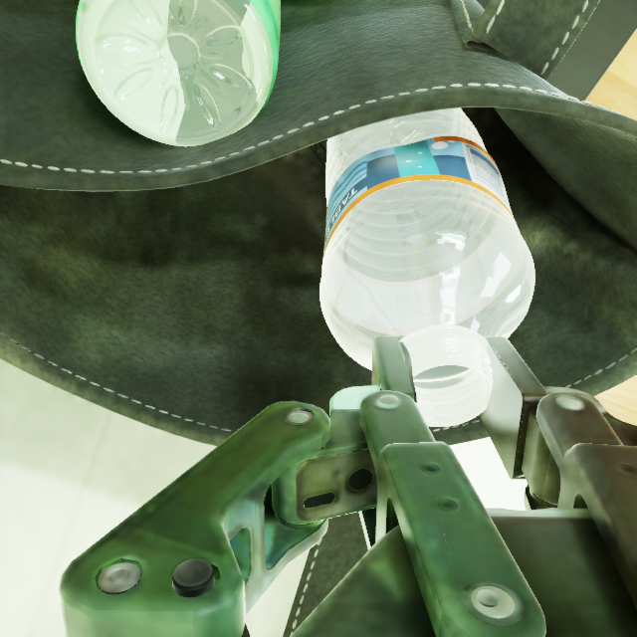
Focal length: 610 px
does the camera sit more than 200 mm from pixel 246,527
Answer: no
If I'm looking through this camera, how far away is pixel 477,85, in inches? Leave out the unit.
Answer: 7.2
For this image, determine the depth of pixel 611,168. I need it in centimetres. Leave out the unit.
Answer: 23.5
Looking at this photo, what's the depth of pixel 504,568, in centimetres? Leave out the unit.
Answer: 7.5
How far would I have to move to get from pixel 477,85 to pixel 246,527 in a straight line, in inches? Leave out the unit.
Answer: 5.7
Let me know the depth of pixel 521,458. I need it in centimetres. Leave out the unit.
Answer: 13.7
